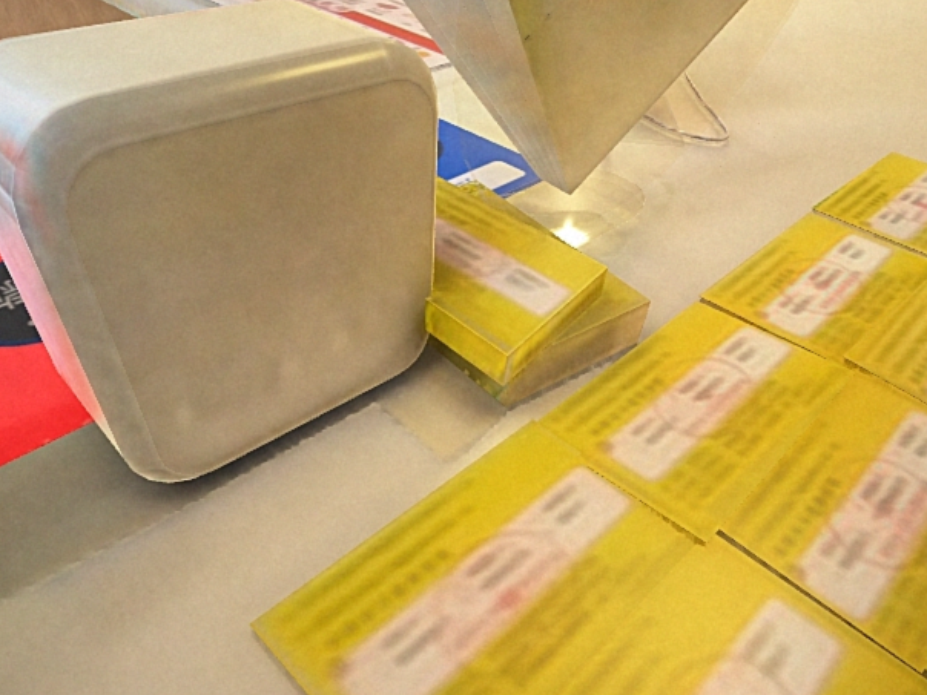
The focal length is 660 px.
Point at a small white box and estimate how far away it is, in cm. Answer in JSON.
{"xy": [254, 174], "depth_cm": 12.5}
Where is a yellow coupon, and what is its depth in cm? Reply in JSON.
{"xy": [884, 459], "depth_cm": 18.1}
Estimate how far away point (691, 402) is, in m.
0.19
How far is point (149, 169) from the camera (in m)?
0.11
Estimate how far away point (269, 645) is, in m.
0.14
